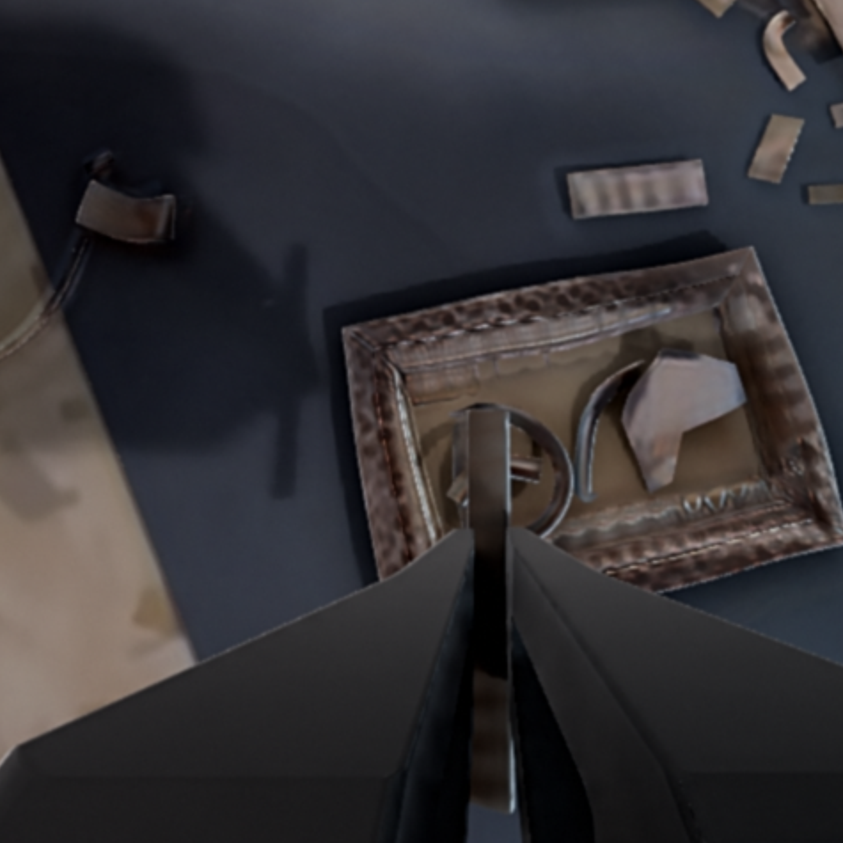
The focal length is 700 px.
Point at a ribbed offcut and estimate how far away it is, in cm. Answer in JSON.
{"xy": [650, 183], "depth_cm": 17.1}
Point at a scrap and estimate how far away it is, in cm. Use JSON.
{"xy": [105, 212], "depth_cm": 16.5}
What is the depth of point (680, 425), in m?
0.149
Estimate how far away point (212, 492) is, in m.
0.157
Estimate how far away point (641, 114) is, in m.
0.179
